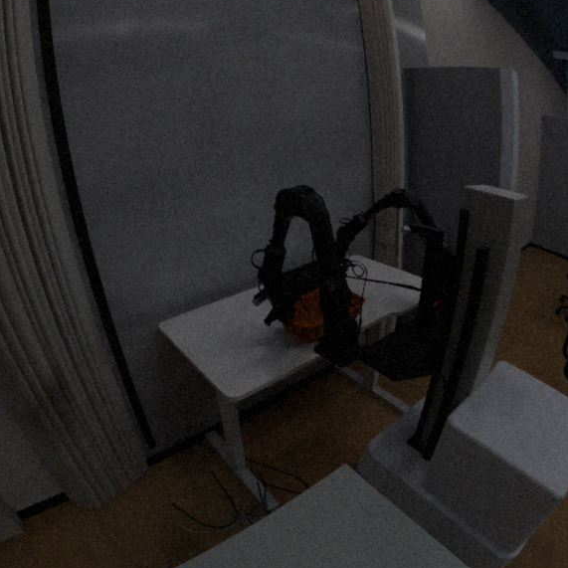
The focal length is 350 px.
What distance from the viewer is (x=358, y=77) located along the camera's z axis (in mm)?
1715

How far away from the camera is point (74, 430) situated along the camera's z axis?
44.18 inches

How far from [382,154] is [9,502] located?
8.717ft

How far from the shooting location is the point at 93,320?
3.876 feet

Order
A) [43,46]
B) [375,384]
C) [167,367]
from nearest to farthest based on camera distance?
1. [43,46]
2. [167,367]
3. [375,384]

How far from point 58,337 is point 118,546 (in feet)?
3.112

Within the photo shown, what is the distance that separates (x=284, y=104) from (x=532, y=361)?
2.417m

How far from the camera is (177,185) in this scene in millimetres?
1293

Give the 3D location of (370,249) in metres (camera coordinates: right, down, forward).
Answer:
(0.535, -0.225, 2.157)

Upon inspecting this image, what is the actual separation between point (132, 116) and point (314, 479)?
5.576 feet

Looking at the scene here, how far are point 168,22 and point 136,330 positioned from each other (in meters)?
1.256

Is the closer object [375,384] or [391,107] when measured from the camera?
[391,107]

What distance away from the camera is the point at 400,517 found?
68.6cm

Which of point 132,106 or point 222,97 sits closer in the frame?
point 132,106

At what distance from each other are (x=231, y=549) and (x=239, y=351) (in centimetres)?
65.1

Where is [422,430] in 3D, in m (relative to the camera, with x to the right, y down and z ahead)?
(0.505, 0.491, 1.116)

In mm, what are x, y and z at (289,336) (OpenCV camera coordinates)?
(22, 185, 1237)

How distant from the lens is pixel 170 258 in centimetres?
135.8

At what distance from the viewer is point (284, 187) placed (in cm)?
161.6

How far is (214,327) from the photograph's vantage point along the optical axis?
4.322 ft

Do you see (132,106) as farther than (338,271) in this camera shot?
Yes

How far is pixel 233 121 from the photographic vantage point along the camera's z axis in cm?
136.1

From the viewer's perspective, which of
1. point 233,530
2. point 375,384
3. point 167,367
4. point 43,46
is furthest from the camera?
point 375,384
